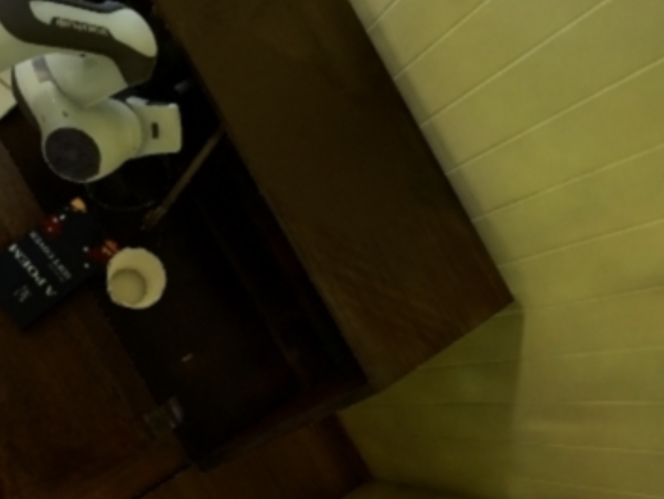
Operator: How much farther into the scene does the spot at x=360, y=479 lie than the spot at x=535, y=219? Round it.
Robot: approx. 4 feet
Operator: Distance of the black thick book at x=66, y=234 relative to the spot at x=360, y=479? Round it.
Robot: approx. 4 feet
Operator: how about the spot at x=205, y=119, is it farther than 2 feet from the camera
Write 1 for yes and 0 for no.
Robot: 1
Operator: How far is the spot at x=8, y=93 from me, looking through this camera? Round it.
Robot: approx. 4 feet
Operator: Depth of the black thick book at x=66, y=234 from the viewer? Round it.
Robot: approx. 4 feet
Operator: What's the 3D distance the spot at x=279, y=373 to the spot at x=8, y=93? Round it.
Robot: approx. 2 feet
